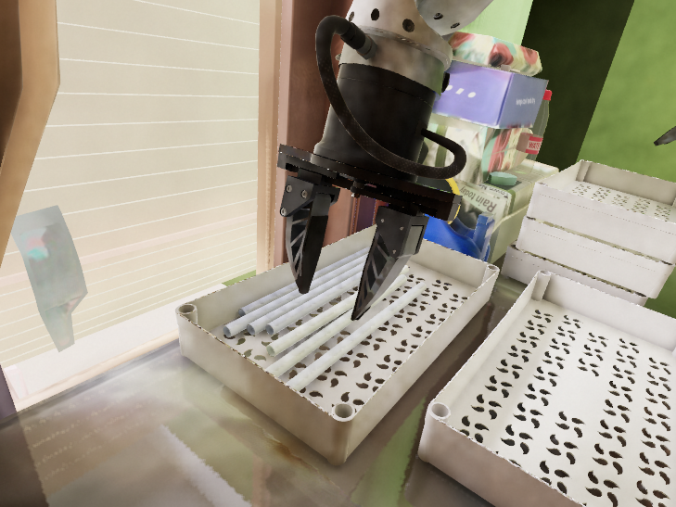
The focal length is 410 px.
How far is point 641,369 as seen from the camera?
1.426 ft

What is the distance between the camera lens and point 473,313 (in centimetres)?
50.7

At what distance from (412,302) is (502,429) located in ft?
0.671

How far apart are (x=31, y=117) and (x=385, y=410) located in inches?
12.21

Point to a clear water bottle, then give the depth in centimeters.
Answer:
(529, 142), 71.5 centimeters

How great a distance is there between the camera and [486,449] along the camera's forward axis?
0.276 m

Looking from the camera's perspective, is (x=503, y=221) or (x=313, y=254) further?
(x=503, y=221)

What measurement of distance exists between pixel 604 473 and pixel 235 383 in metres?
0.320

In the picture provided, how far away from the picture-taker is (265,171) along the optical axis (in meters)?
0.613

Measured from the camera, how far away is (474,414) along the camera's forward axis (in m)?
0.358

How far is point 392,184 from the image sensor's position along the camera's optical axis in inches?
10.68

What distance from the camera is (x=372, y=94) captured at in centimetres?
26.2

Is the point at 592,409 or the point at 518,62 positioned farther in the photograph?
the point at 518,62

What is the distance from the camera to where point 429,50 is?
256 mm

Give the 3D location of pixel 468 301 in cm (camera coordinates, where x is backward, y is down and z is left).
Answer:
(-46.4, 5.6, -15.5)

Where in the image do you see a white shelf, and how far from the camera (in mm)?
(597, 312), 517 mm

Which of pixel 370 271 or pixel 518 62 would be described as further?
pixel 518 62

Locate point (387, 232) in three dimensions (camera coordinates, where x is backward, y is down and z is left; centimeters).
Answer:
(-27.7, -1.4, -3.5)

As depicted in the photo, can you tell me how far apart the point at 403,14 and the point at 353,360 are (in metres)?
0.302
